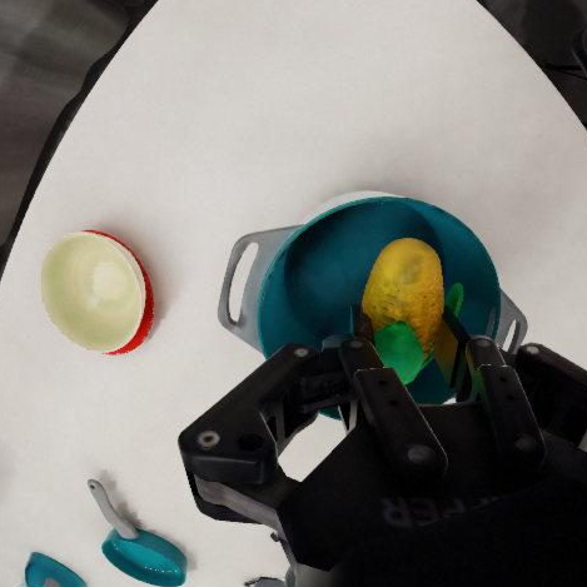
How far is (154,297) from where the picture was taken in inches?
10.05

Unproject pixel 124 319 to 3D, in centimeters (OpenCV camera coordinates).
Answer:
(-12.0, 1.9, 24.7)

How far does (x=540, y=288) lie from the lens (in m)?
0.232

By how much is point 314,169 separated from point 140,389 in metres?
0.219

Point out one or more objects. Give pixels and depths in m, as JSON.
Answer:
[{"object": "yellow toy food", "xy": [398, 331], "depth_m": 0.134}, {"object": "small teal frying pan", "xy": [154, 568], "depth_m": 0.396}, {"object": "small pale green bowl", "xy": [89, 275], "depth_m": 0.244}]

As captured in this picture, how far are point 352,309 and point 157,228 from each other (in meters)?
0.150

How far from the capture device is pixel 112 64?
20.0 cm

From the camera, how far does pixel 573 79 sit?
30.19 inches

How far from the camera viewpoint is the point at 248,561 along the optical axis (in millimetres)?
370

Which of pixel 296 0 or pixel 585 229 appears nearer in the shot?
pixel 296 0

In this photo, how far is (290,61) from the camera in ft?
0.642

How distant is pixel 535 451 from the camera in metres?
0.065

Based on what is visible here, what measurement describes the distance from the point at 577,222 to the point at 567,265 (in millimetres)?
34

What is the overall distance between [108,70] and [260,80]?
0.109 meters

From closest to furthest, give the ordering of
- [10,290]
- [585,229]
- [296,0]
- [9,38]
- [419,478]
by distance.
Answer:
[419,478], [296,0], [585,229], [10,290], [9,38]

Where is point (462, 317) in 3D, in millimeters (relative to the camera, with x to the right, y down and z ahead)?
(94, 14, 194)

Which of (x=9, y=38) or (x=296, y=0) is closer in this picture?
(x=296, y=0)

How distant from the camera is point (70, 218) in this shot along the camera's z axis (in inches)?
9.43
